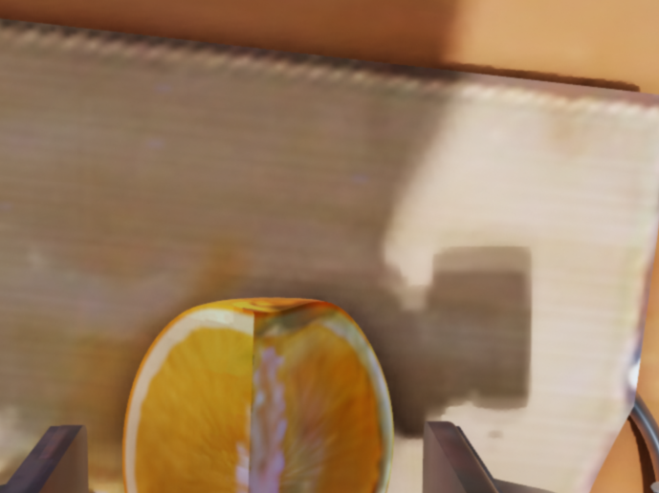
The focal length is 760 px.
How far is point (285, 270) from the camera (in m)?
0.187
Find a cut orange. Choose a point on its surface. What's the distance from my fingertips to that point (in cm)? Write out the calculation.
Where the fingertips would meet: at (255, 451), depth ~ 17.4 cm
Cut orange: at (233, 451), depth ~ 15.2 cm
Ahead = object depth - fingertip depth = 15.2 - 17.4 = -2.2 cm
Right of the fingertips ~ -0.4 cm
Down from the fingertips ~ -0.7 cm
Total distance = sqrt(ahead**2 + right**2 + down**2) = sqrt((-2.2)**2 + (-0.4)**2 + (-0.7)**2) = 2.3 cm
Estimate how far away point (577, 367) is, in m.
0.189
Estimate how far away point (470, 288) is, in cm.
18.8
